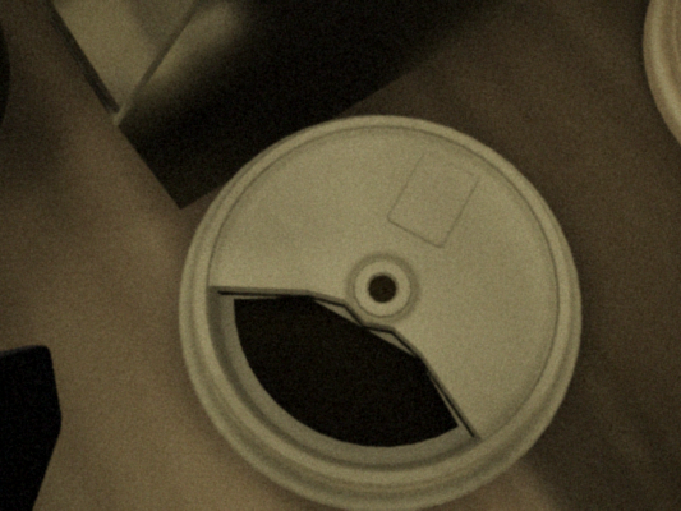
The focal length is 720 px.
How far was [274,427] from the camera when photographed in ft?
0.50

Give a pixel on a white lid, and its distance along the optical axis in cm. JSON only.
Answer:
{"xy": [381, 224], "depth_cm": 15.9}

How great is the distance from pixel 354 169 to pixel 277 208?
0.064ft

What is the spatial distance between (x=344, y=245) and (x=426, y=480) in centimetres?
5.2

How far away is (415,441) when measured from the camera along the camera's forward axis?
0.501 feet

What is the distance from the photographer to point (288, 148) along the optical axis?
6.39 inches

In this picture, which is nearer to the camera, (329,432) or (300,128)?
(329,432)

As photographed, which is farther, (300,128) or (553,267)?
(300,128)

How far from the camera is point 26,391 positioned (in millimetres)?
100

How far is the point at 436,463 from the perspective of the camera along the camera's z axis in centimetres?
14.6

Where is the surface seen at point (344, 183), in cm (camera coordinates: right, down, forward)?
(0.1, -1.6, 16.1)

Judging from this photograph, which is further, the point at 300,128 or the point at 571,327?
the point at 300,128

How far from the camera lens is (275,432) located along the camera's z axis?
0.487 feet

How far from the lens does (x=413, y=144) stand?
6.42 inches

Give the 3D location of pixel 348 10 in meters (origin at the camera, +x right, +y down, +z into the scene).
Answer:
(0.002, -0.050, 0.147)

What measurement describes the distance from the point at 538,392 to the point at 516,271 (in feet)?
0.09

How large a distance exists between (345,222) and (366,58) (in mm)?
42

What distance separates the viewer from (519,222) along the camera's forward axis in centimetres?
15.8
